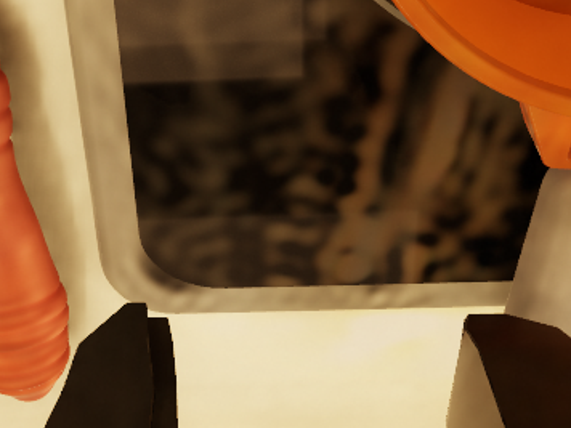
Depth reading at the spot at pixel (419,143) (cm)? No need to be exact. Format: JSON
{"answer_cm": 17}
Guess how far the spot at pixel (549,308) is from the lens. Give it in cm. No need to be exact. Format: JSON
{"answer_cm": 15}
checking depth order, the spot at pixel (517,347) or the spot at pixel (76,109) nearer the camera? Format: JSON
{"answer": "spot at pixel (517,347)"}
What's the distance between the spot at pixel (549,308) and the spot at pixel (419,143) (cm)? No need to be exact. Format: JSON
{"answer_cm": 4}
